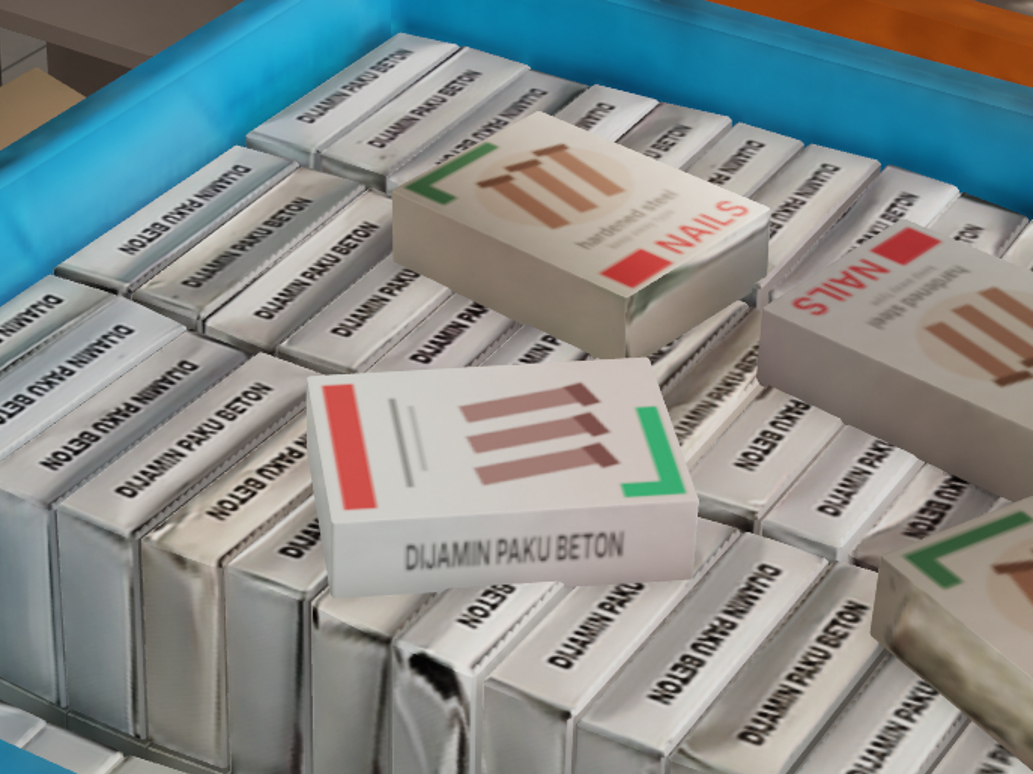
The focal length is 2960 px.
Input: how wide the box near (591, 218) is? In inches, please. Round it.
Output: Around 4 inches across.
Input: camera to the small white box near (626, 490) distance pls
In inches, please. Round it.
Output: Roughly 29 inches.
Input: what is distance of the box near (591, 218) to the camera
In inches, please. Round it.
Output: Roughly 33 inches from the viewpoint.
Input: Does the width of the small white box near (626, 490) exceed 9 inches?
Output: no
